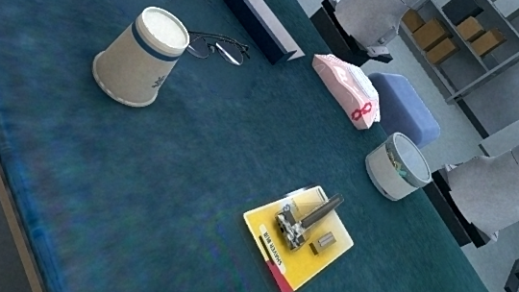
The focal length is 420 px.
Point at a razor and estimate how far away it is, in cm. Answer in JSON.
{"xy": [285, 234], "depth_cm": 45.6}
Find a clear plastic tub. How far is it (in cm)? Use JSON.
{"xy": [398, 182], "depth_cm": 67.9}
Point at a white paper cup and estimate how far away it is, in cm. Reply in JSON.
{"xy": [151, 50], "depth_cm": 39.4}
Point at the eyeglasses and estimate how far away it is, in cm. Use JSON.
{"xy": [226, 49], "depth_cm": 62.5}
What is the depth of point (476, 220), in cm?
86.0
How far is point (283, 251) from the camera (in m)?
0.452
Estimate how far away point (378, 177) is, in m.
0.694
